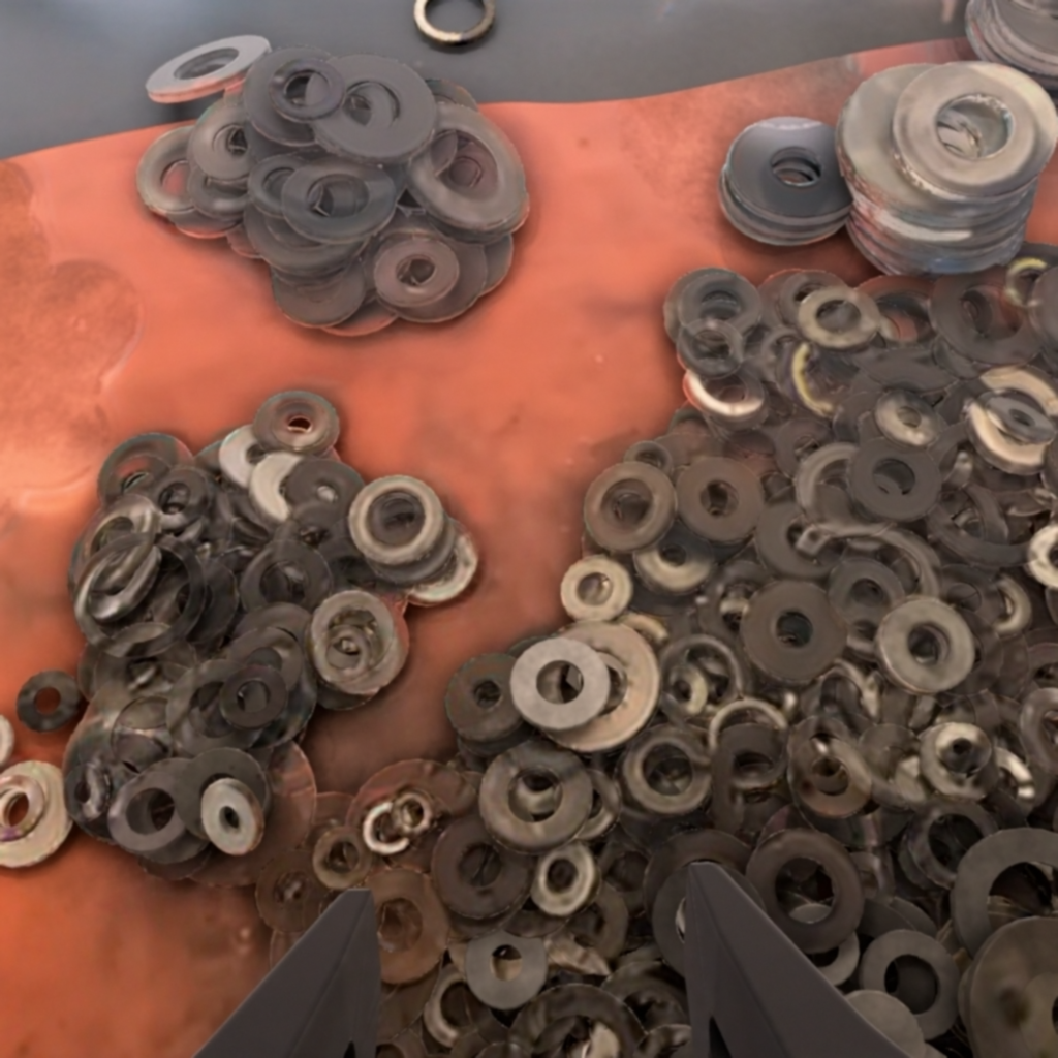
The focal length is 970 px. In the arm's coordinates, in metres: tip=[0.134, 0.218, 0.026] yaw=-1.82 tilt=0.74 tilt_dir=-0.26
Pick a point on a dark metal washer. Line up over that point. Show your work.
Dark metal washer: pixel (763, 861)
Where the gripper would land: (532, 904)
Error right in the image ≈ 0.036 m
Error up in the image ≈ 0.006 m
Image right, in the arm's axes = (cos(yaw), sin(yaw)) = (cos(-1.82), sin(-1.82)) = (-0.247, -0.969)
Image up, in the arm's axes = (-sin(yaw), cos(yaw)) = (0.969, -0.247)
Move = error right × image right + error up × image up = 0.036 × (-0.247, -0.969) + 0.006 × (0.969, -0.247) = (-0.003, -0.036) m
Target = tip + move = (0.134, 0.218) + (-0.003, -0.036) = (0.131, 0.182) m
Distance to move = √((-0.003)² + (-0.036)²) = 0.036 m
Lined up before the move (within 0.02 m)? 0.036 ≥ 0.02, so no
